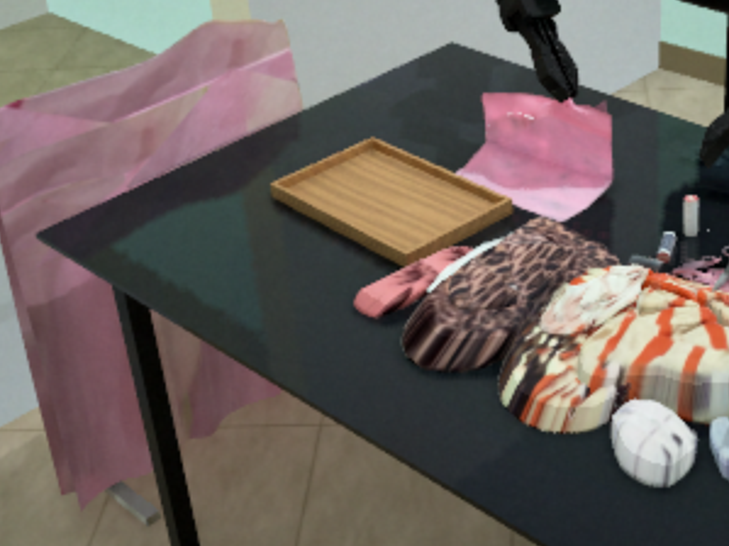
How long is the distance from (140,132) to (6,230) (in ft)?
0.977

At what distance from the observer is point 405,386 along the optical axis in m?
1.725

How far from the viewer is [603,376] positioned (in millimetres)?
1655

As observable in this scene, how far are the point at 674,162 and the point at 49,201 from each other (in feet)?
3.494

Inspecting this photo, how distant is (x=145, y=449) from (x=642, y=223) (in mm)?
1151

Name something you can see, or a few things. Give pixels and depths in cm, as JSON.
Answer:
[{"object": "wooden tray", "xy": [471, 220], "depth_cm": 202.1}, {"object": "leopard print fabric", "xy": [476, 298], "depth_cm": 180.7}, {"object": "pink fabric", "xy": [561, 142], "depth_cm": 211.2}]

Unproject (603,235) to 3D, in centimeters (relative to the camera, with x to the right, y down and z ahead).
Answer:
(35.8, -5.7, 199.3)

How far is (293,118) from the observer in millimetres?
2455

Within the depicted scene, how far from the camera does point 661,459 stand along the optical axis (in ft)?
5.015

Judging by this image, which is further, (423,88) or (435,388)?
(423,88)

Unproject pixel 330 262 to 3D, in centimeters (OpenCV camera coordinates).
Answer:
(-5.1, -1.7, 200.6)

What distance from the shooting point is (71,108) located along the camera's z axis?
2.291 metres

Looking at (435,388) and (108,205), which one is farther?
(108,205)

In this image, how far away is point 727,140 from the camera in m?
1.788

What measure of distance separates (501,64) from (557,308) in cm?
91.6

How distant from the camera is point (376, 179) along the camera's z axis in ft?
7.221

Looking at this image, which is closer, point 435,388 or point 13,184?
point 435,388

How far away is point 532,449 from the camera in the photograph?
5.226 ft
